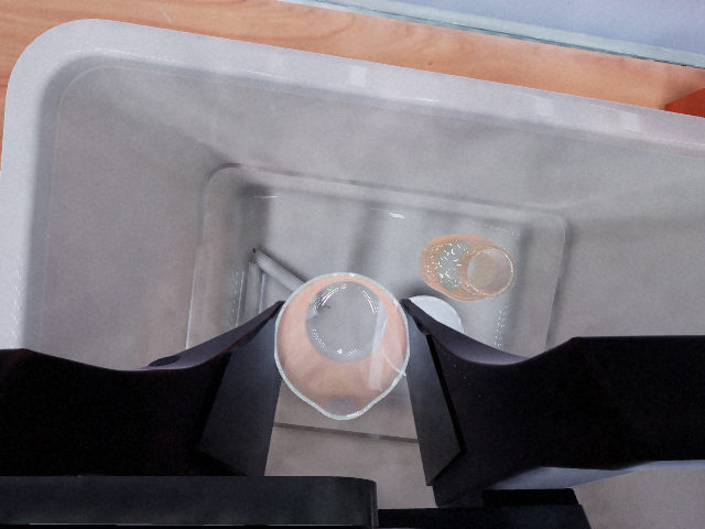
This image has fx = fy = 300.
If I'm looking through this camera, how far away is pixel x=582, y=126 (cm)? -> About 10.2 centimeters
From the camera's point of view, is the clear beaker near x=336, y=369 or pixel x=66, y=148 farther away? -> The clear beaker near x=336, y=369
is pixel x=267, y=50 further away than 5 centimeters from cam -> Yes
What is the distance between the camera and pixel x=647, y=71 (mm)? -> About 247 millimeters
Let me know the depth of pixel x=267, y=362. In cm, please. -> About 11.0 centimeters
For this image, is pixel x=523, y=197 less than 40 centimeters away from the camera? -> Yes
